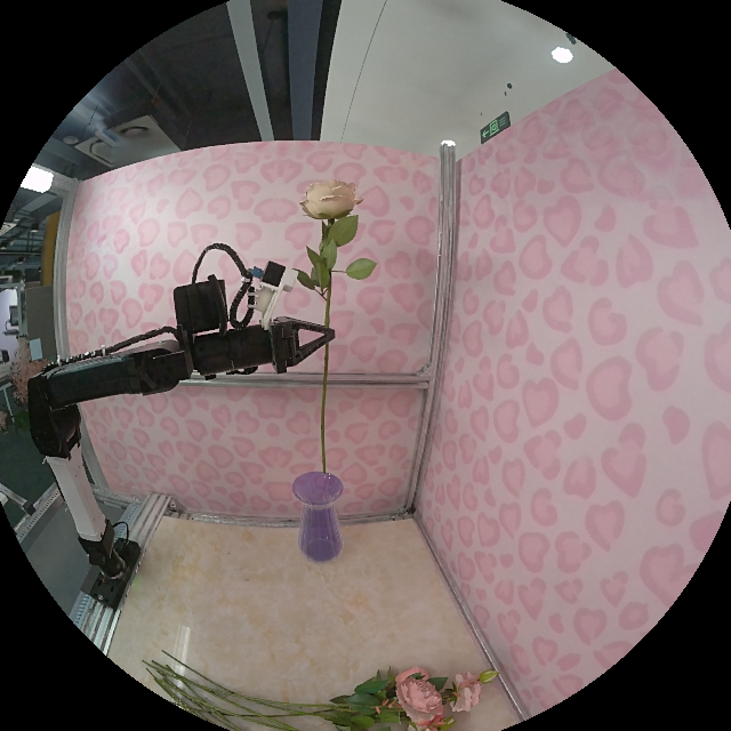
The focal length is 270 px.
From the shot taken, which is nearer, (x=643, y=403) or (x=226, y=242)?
(x=643, y=403)

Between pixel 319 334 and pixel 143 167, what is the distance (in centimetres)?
65.0

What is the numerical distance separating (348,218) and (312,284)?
0.11 metres

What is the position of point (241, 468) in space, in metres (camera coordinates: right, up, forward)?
(-0.326, -0.272, 0.619)

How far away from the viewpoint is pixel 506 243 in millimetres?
390

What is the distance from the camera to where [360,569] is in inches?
18.97

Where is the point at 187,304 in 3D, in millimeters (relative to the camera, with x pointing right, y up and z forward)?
(-226, 78, 284)

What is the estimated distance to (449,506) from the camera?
1.772 ft

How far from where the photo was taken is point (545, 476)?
298mm

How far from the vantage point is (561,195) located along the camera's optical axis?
0.26 meters

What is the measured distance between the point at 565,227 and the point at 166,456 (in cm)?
98.4

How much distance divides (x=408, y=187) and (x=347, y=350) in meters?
0.40

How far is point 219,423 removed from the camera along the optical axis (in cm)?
57.8

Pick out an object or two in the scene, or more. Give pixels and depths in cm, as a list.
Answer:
- cream rose flower [332,200]: 31.0 cm

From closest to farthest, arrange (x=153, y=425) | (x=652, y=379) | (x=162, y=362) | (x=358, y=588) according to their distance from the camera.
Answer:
(x=652, y=379)
(x=162, y=362)
(x=358, y=588)
(x=153, y=425)

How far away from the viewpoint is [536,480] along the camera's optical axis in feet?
1.03

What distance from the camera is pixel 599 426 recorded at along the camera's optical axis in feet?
0.74

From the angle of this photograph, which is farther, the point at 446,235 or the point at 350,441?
the point at 350,441
